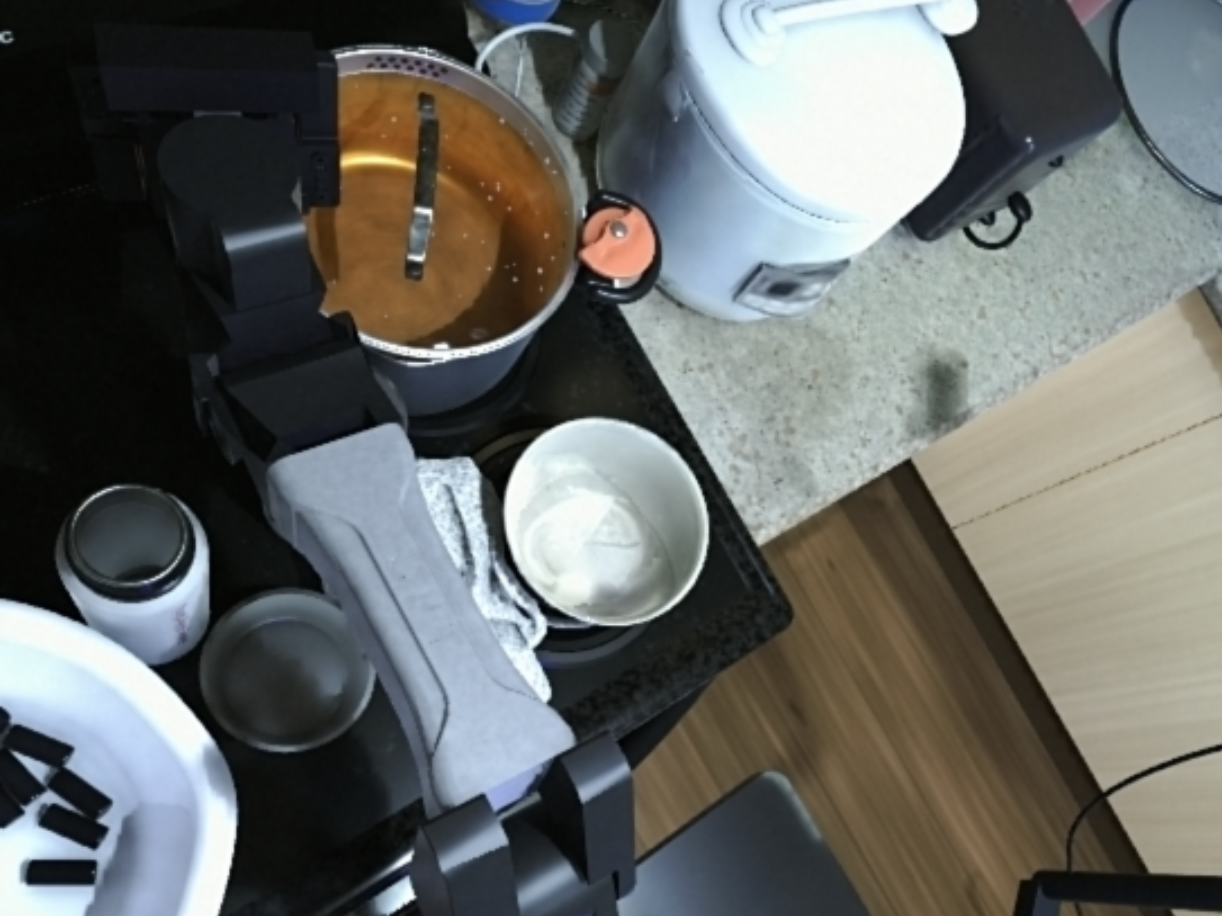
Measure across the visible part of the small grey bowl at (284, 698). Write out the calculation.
True span ≈ 10.9 cm
Edge pixels: (245, 600), (320, 744)
Span in pixels = sqrt((320 - 245)^2 + (744 - 600)^2) = 162 px
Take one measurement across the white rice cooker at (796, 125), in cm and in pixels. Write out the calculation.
True span ≈ 26.3 cm
Edge pixels: (632, 59), (938, 183)
Span in pixels = sqrt((938 - 632)^2 + (183 - 59)^2) = 330 px
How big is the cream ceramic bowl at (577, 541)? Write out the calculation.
True span ≈ 15.7 cm
Edge pixels: (528, 445), (681, 598)
Span in pixels = sqrt((681 - 528)^2 + (598 - 445)^2) = 216 px
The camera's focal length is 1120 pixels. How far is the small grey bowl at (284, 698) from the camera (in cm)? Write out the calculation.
Depth = focal length * true span / span in pixels = 1120 * 10.9 / 162 = 75.4 cm
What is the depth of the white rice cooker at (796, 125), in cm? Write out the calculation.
Depth = focal length * true span / span in pixels = 1120 * 26.3 / 330 = 89.3 cm
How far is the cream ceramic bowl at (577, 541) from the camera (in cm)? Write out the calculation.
Depth = focal length * true span / span in pixels = 1120 * 15.7 / 216 = 81.4 cm
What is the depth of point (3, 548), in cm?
73.8
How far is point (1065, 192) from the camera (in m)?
1.287
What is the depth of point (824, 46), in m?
0.846
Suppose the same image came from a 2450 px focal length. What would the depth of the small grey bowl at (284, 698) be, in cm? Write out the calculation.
Depth = focal length * true span / span in pixels = 2450 * 10.9 / 162 = 164.8 cm
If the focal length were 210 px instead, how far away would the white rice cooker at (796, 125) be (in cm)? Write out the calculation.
Depth = focal length * true span / span in pixels = 210 * 26.3 / 330 = 16.7 cm
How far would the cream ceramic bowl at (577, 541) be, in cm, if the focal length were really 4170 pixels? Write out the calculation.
Depth = focal length * true span / span in pixels = 4170 * 15.7 / 216 = 303.1 cm
